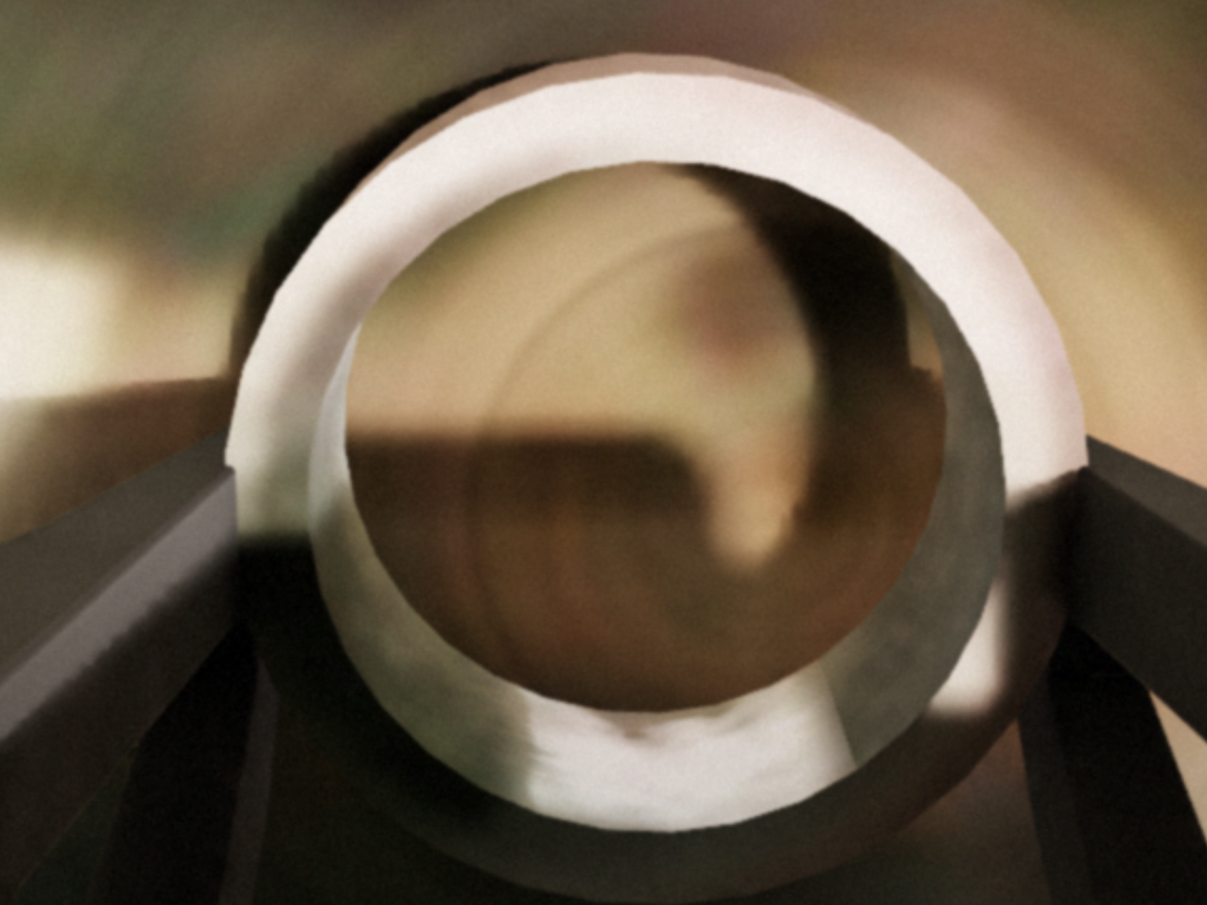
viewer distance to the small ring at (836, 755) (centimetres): 12.6
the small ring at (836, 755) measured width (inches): 2.0
